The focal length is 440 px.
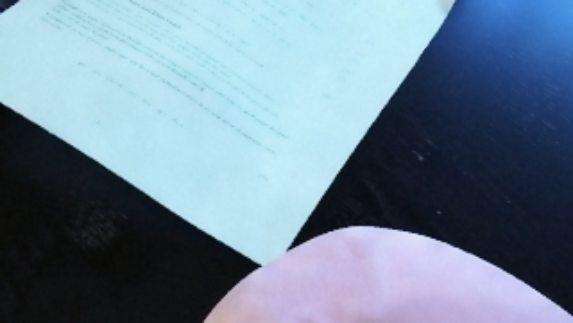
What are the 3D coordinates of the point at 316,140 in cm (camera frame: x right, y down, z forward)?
(1.9, -0.8, 27.2)

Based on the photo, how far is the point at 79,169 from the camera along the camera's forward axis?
261 millimetres

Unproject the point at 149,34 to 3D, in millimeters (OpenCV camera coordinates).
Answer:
(-83, -72, 296)

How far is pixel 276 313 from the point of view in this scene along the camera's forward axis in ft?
0.304

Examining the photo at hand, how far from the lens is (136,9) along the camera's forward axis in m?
0.308

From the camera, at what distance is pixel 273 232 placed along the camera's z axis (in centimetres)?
23.1

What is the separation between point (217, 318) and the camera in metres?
0.104

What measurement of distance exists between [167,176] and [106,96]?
0.061 m

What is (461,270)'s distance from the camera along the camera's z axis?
101mm

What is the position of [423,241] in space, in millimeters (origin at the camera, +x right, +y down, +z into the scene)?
(37, 22, 114)

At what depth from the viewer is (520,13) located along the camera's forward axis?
0.356 meters

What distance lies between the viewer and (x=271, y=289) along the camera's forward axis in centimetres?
10.1

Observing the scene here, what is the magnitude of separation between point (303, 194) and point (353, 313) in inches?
6.24

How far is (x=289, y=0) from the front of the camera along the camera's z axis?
1.095 ft
